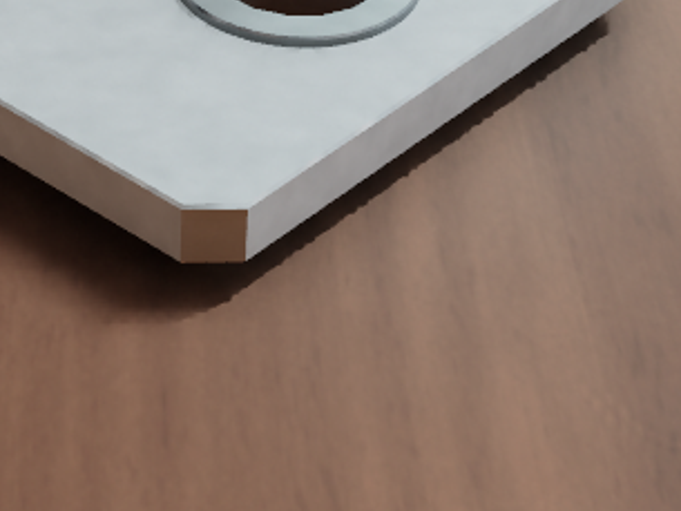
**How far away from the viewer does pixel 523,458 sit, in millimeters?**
248 mm.

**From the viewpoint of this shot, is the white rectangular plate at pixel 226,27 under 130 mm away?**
No.

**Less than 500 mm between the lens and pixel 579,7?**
Yes.

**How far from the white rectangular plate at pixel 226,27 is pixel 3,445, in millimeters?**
62 mm.

